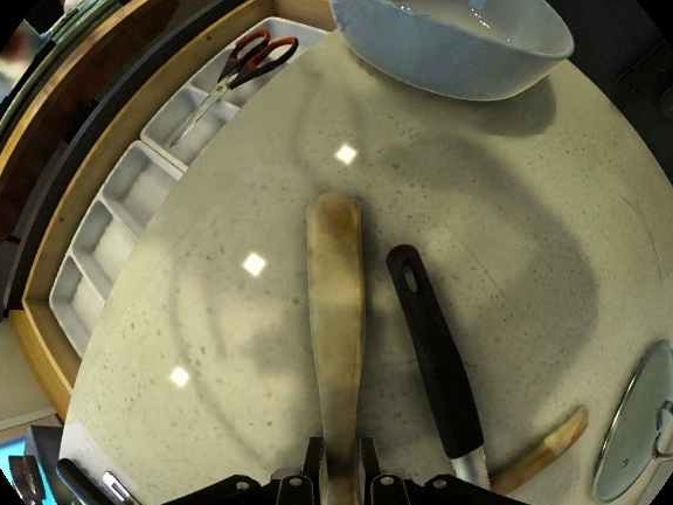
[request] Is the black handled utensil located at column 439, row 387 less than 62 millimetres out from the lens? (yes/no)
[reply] no
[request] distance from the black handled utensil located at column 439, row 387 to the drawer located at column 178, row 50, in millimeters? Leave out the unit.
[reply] 455
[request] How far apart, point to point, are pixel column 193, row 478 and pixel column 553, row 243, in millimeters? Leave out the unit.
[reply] 274
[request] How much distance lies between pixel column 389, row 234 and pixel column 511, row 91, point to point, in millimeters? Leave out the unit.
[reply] 123
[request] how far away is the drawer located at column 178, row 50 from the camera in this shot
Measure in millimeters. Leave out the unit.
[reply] 259
